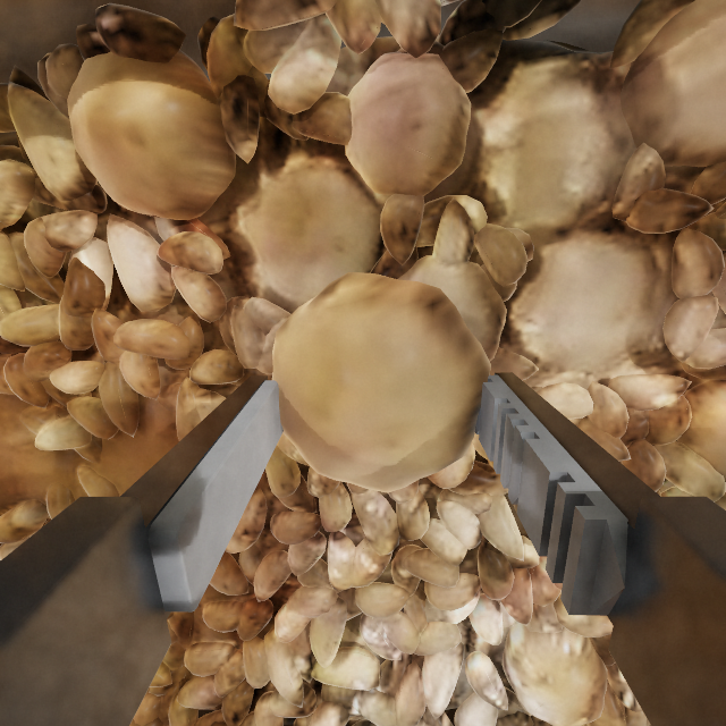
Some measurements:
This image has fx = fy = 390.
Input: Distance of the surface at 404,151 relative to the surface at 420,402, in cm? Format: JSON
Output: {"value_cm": 7.1}
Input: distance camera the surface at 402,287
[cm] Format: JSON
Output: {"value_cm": 7.5}
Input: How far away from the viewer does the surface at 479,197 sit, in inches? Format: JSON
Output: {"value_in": 5.1}
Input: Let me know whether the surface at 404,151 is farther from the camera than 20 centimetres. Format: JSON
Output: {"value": false}
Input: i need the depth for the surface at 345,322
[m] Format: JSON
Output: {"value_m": 0.069}
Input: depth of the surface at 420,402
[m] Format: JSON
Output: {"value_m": 0.067}
